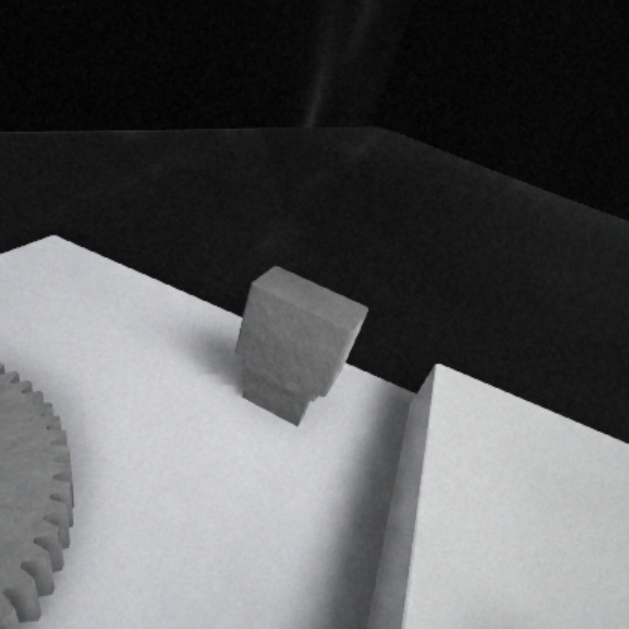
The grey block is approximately 21mm in width.
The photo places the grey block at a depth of 78mm.
